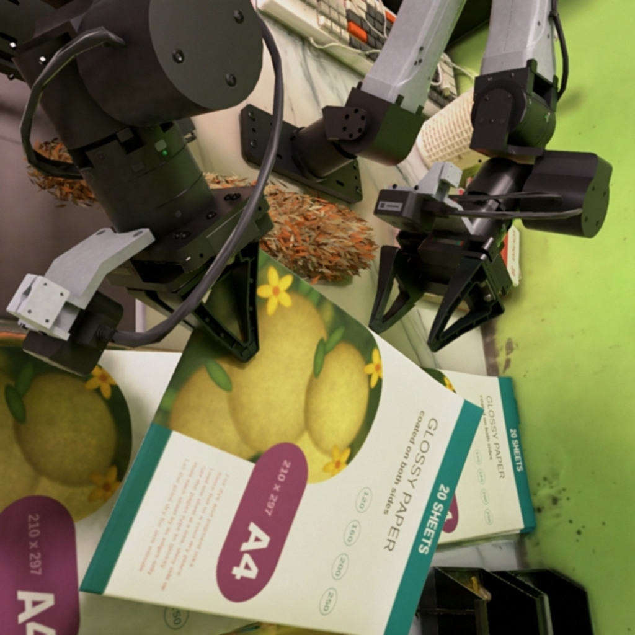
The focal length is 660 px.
Operator: What's the camera depth reading for the photo paper pack seen at x=317, y=425 (metres)? Reply in plain English.
Robot: It's 0.471 m away.
Operator: Depth reading at point x=412, y=317 (metres)? Reply in plain English.
Robot: 0.923 m or so.
Operator: How much distance separates the camera from point x=396, y=567 (metres)? Reply in plain English.
Robot: 0.562 m, roughly.
Operator: Checking: how far is point x=580, y=120 from my camera right now (metres)? Reply in plain English.
Robot: Its depth is about 0.995 m.
